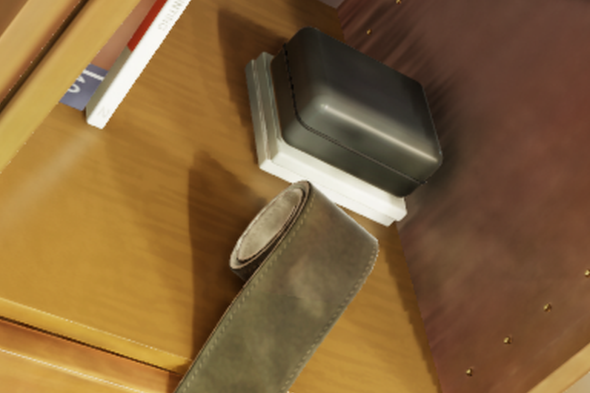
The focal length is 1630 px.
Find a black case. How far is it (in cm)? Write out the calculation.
Location: (395, 140)
Opposite edges: (270, 70), (442, 159)
Size in the image = √((442 - 270)² + (159 - 70)²) = 194 px
Real size ≈ 11.8 cm
Distance = focal length · real size / size in the image = 1630 · 11.8 / 194 = 99.1 cm
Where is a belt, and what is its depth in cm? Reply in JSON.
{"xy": [301, 227], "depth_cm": 84.4}
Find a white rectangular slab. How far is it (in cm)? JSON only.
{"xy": [323, 175], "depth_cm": 97.5}
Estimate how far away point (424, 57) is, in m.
1.057
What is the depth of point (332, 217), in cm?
85.8
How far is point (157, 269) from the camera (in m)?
0.855
